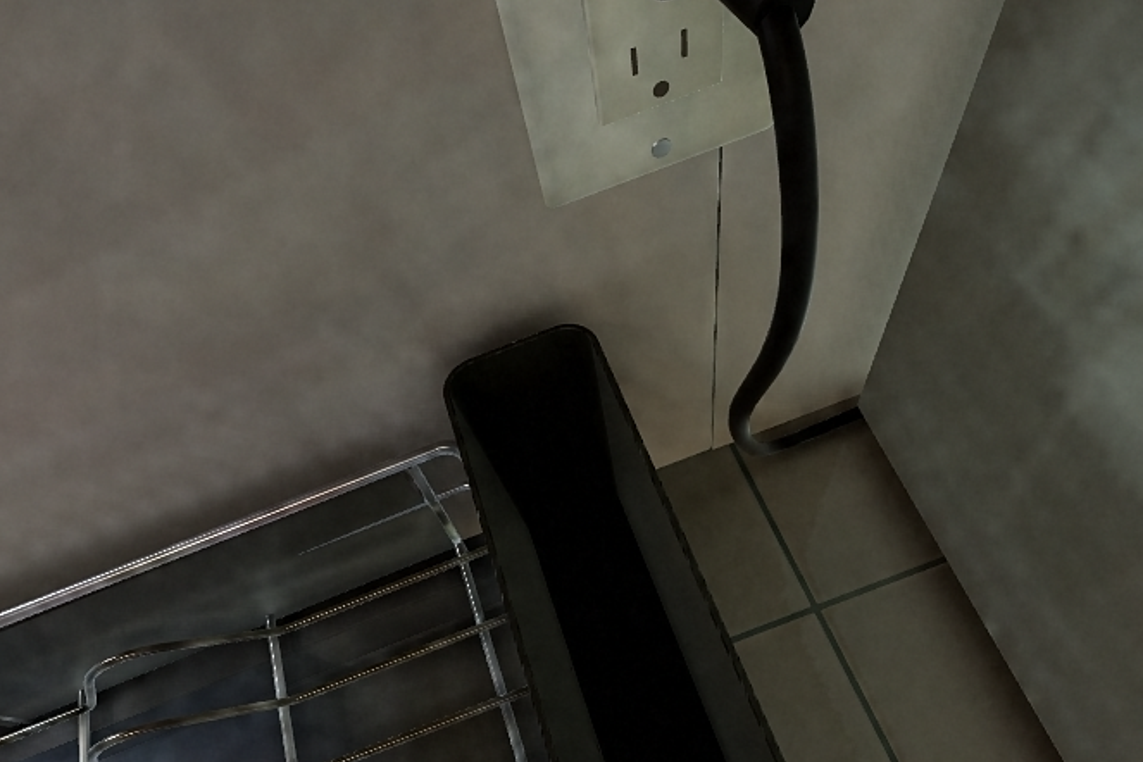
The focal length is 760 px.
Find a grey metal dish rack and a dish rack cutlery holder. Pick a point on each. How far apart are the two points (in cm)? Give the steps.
Grey metal dish rack: pixel (397, 531), depth ~ 30.5 cm
Dish rack cutlery holder: pixel (531, 487), depth ~ 31.6 cm
Difference across the image ~ 5.7 cm
Depth difference = 31.6 - 30.5 = 1.1 cm
Straight-line distance = sqrt(difference across the image**2 + depth difference**2) = sqrt(5.7**2 + 1.1**2) = 5.8 cm
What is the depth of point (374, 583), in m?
0.34
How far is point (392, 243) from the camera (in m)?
0.20
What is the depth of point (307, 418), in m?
0.26
